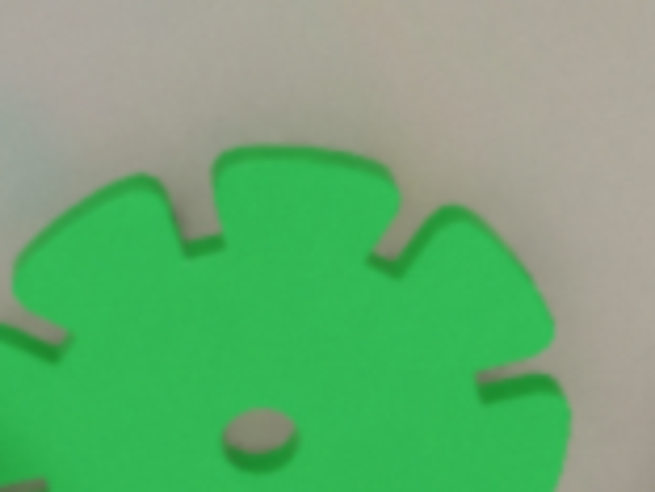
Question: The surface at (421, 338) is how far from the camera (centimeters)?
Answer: 10 cm.

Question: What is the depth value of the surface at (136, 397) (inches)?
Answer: 4 in.

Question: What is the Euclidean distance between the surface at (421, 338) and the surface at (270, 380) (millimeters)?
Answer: 8 mm.

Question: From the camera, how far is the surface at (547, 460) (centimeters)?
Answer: 10 cm.

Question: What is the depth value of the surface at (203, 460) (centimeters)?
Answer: 10 cm.

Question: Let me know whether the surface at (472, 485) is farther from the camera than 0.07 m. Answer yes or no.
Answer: Yes.

